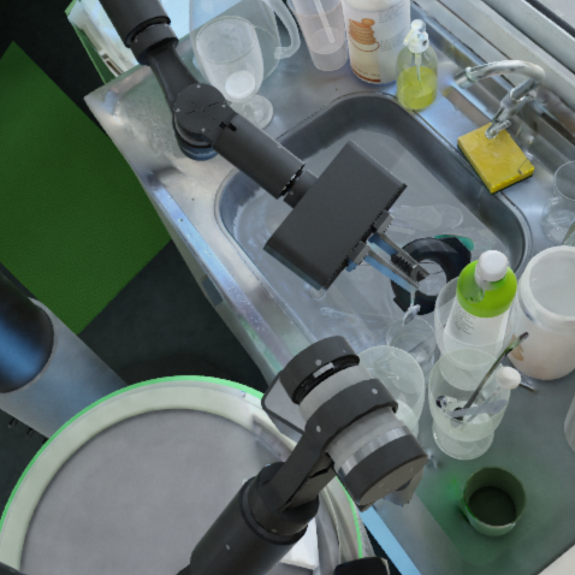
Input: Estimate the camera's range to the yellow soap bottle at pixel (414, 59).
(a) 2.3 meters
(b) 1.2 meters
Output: (b) 1.2 meters
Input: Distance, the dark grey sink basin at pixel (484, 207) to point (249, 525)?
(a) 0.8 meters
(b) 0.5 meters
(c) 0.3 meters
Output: (a) 0.8 meters
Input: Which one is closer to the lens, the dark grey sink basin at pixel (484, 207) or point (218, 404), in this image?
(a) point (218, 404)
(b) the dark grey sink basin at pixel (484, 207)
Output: (a) point (218, 404)
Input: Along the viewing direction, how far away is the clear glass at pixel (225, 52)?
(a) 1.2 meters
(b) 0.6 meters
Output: (a) 1.2 meters
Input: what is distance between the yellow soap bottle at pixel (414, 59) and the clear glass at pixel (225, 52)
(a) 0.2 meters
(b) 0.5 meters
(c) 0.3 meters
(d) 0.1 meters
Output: (c) 0.3 meters
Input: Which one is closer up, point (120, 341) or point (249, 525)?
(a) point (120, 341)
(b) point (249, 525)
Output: (b) point (249, 525)
